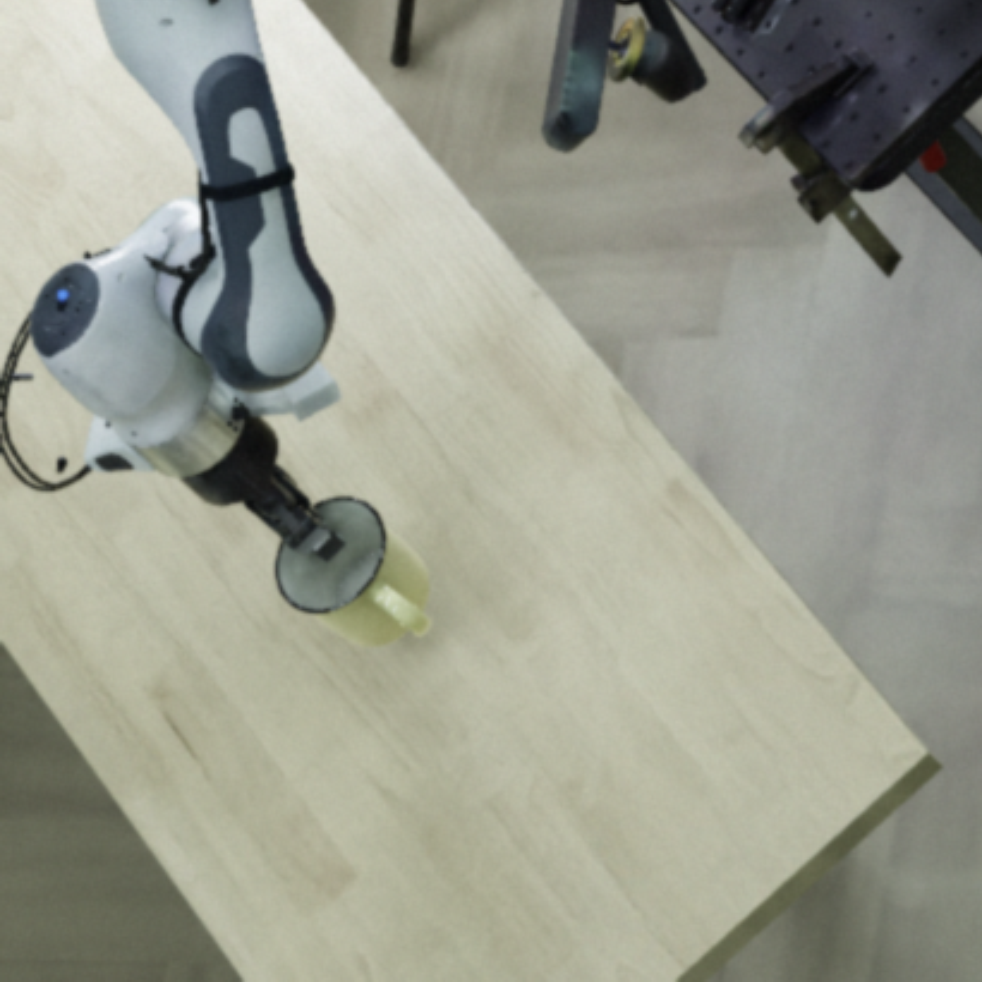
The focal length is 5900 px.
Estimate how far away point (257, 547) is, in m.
4.64
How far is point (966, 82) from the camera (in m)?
4.46
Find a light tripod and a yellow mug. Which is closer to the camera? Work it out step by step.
Light tripod: pixel (403, 32), depth ≈ 562.8 cm
Yellow mug: pixel (379, 576), depth ≈ 442.7 cm
Comparison: 442.7 < 562.8
Closer: yellow mug
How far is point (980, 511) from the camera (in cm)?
519.7
